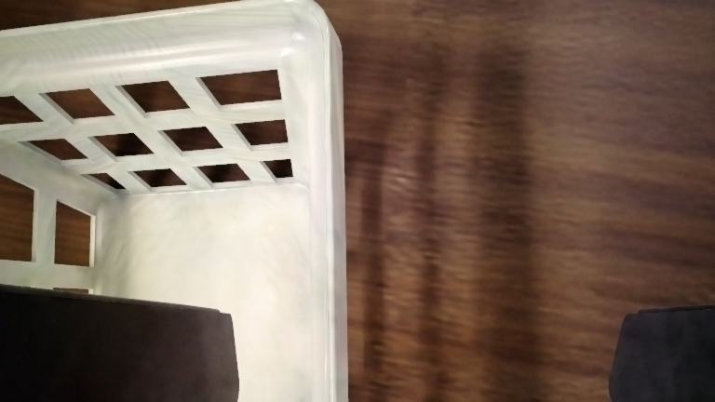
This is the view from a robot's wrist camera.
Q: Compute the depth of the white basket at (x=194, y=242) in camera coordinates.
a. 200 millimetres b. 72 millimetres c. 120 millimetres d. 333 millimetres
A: a.
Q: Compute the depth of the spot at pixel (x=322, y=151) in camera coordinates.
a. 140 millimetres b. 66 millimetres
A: a.
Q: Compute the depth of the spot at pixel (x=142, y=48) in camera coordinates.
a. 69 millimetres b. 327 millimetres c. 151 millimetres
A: c.
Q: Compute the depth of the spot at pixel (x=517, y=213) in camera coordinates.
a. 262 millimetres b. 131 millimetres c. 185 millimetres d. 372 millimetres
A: c.
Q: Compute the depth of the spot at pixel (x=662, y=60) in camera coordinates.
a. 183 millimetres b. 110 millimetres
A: a.
